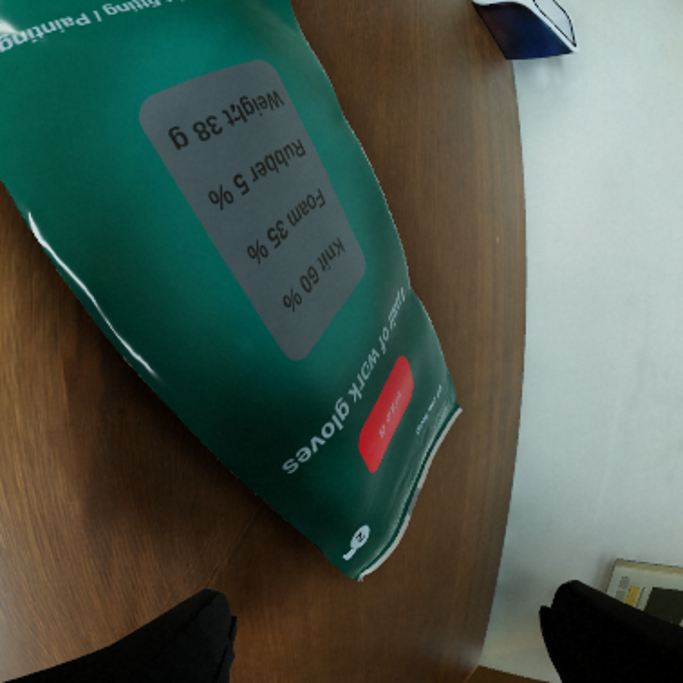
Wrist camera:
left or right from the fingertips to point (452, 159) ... Right.
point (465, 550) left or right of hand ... Right.
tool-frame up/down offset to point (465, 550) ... Down: 16.7 centimeters.
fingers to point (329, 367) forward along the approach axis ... 7.5 centimeters.
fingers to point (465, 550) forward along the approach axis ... 23.1 centimeters.
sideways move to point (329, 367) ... Left: 2.0 centimeters.
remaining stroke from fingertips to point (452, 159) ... 21.7 centimeters.
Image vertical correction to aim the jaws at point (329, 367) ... Up.
